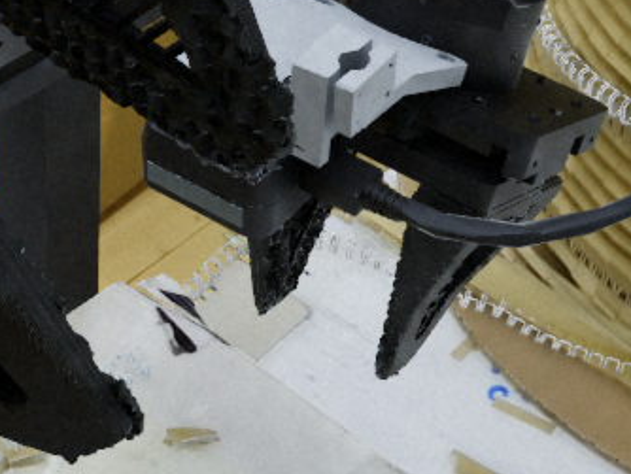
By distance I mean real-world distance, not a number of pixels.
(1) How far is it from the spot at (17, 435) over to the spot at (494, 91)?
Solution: Around 9.6 inches.
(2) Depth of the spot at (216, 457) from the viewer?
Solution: Around 24.0 inches.
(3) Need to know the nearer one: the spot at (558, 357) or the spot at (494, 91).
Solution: The spot at (494, 91).
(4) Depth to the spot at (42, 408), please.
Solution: Around 9.1 inches.
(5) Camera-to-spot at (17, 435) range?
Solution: Around 9.4 inches.
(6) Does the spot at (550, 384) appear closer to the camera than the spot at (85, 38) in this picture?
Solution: No.
